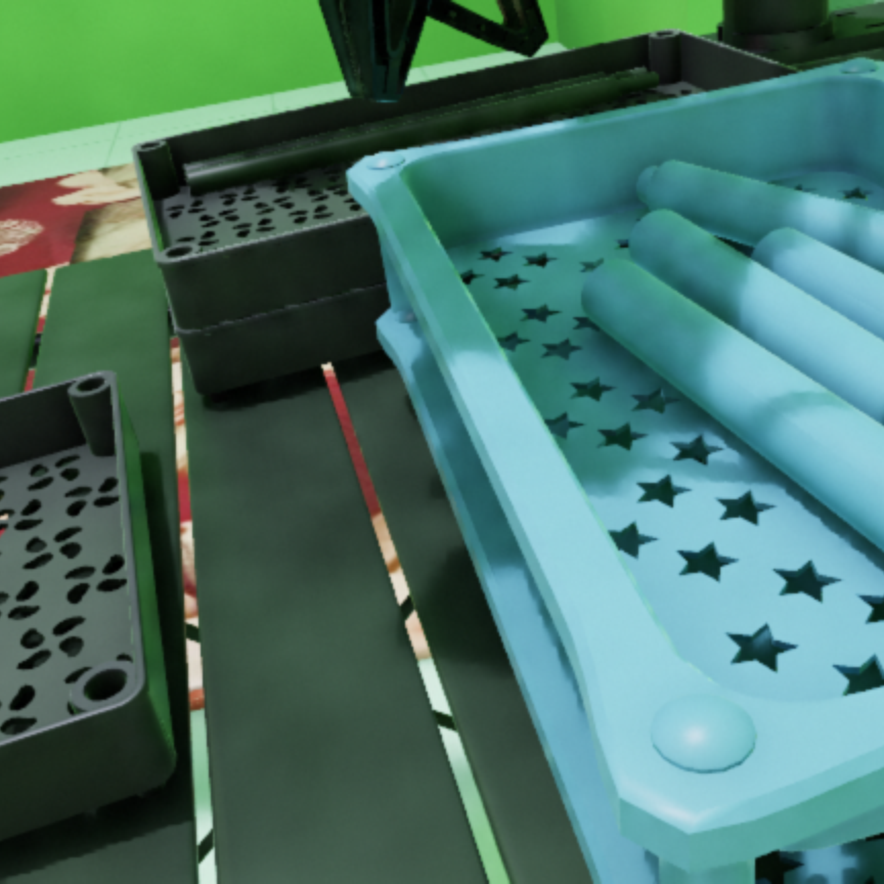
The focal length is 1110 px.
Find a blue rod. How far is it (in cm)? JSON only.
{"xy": [717, 363], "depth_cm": 24.4}
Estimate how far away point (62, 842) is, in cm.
24.7
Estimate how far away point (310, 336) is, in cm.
40.8
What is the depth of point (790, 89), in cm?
37.0
